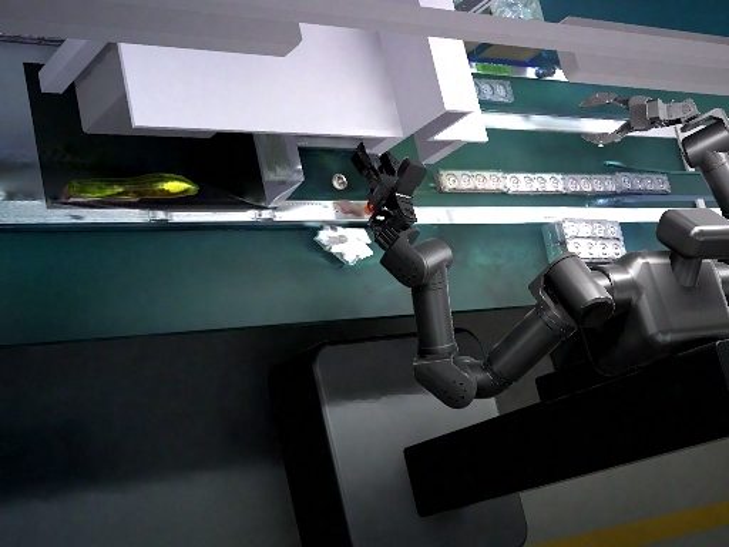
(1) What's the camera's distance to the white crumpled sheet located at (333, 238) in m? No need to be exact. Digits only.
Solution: 2.7
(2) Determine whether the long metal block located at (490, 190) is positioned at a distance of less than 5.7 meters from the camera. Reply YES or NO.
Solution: YES
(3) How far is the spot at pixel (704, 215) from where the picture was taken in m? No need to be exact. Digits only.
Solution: 2.5
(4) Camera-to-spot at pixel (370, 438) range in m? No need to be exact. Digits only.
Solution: 3.1
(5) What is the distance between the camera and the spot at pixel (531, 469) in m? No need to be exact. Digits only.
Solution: 2.8
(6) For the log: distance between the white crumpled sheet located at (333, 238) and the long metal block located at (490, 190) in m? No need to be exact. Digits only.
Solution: 0.5
